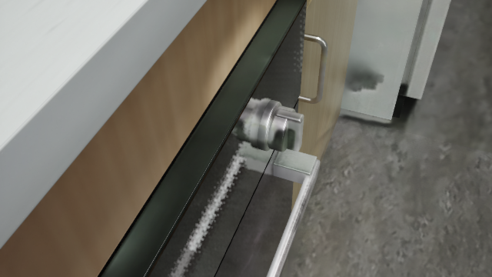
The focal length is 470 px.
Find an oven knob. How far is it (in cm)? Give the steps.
Location: (274, 120)
Edge pixels: (278, 150), (282, 106)
Size in pixels = √((282 − 278)² + (150 − 106)²) = 44 px
Real size ≈ 3.8 cm
Distance = focal length × real size / size in pixels = 470 × 3.8 / 44 = 40.6 cm
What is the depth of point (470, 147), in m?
1.273
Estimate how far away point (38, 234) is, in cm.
19.8
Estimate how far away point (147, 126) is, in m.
0.265
